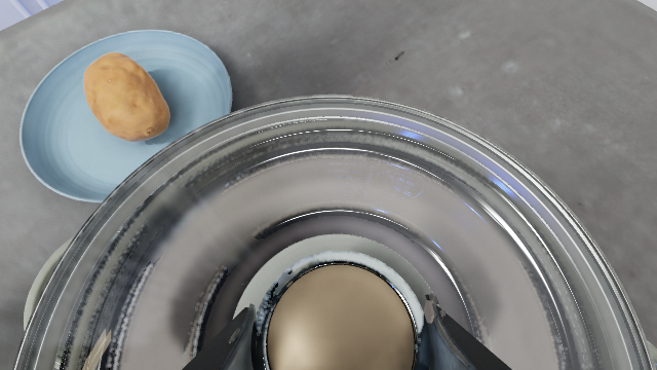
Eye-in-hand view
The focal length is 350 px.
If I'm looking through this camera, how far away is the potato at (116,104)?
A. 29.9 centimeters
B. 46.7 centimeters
A
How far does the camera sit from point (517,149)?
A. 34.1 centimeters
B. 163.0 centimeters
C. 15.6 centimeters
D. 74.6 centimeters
A
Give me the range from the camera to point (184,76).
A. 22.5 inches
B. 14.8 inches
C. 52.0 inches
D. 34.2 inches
B
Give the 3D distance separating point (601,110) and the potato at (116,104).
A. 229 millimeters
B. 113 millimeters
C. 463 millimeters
C
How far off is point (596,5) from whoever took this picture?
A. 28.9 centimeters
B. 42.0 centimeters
B
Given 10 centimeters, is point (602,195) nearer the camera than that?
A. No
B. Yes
A
